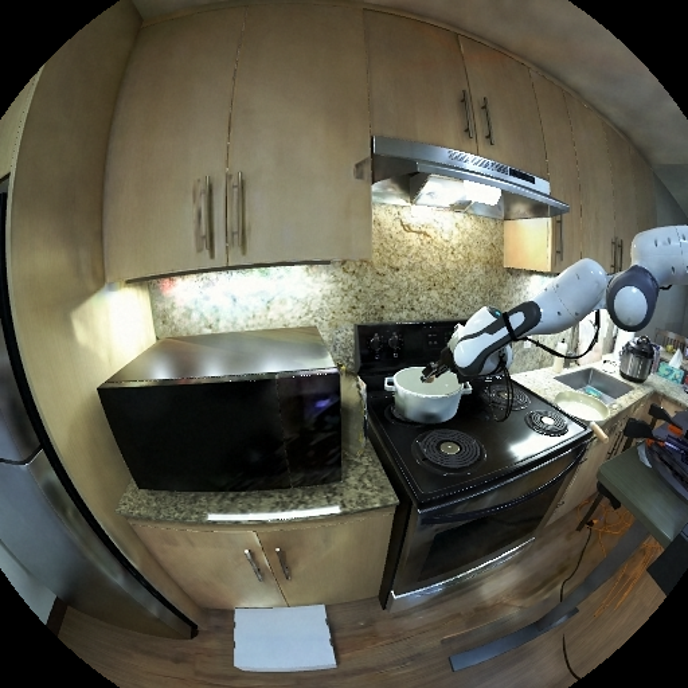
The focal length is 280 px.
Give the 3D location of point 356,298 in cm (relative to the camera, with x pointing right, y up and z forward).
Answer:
(5.0, 17.7, 109.9)

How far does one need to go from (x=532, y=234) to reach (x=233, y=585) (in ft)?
5.996

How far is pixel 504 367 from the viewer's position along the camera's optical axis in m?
0.632

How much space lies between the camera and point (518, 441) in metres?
0.751

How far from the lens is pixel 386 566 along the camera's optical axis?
2.712ft

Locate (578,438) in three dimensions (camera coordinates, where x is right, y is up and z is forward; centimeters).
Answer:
(79.3, -32.1, 68.7)

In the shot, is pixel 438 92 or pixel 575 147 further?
pixel 575 147

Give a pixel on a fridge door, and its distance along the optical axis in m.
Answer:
(125,577), 0.455 m

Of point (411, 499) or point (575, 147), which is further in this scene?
point (575, 147)

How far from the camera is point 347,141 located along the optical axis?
0.651m

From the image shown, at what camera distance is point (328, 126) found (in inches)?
24.70

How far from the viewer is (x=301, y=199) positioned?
2.232 feet

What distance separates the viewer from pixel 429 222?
1063 mm

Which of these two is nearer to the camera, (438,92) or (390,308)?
(438,92)

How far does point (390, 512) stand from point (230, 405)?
52.5 centimetres

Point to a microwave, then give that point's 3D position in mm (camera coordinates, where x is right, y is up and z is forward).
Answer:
(238,380), at (-225, -79, 572)

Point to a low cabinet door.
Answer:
(328, 558)

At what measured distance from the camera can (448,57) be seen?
0.591 metres

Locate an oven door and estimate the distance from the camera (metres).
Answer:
(437, 530), 0.624 metres

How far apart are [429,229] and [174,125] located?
1.008 m

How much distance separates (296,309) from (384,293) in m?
0.358
